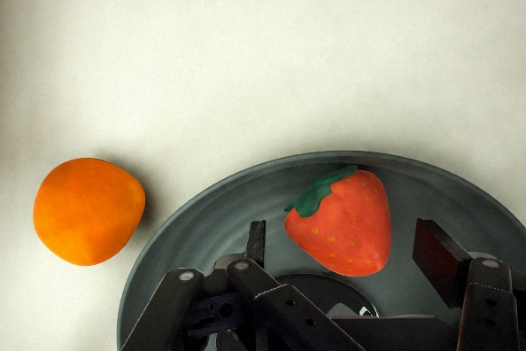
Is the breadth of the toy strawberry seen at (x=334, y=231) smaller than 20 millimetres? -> No
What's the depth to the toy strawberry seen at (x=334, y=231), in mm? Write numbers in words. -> One hundred fifty-two millimetres
